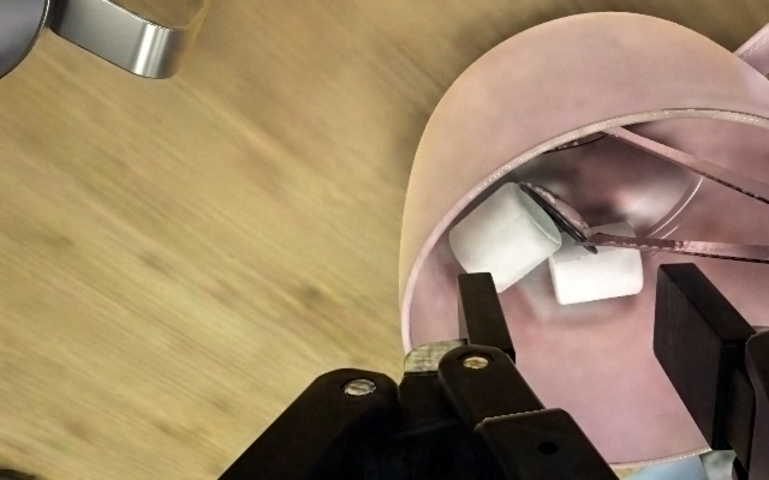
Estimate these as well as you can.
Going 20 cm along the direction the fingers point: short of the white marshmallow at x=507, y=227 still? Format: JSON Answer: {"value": false}
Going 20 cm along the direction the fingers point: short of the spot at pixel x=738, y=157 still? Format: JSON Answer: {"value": false}
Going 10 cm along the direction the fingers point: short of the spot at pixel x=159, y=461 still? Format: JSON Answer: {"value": true}
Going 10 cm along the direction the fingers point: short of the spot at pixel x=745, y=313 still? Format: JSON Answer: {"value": false}
